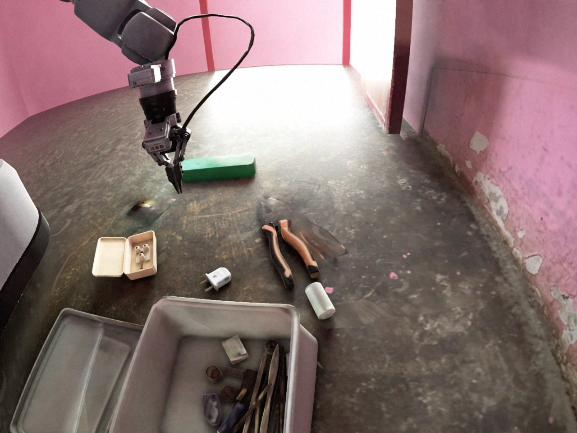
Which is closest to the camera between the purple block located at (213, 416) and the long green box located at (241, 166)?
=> Closer: the purple block
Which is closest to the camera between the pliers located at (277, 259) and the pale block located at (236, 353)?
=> Closer: the pale block
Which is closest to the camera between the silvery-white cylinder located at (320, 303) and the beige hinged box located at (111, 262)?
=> Closer: the silvery-white cylinder
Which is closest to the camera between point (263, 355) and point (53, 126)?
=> Closer: point (263, 355)
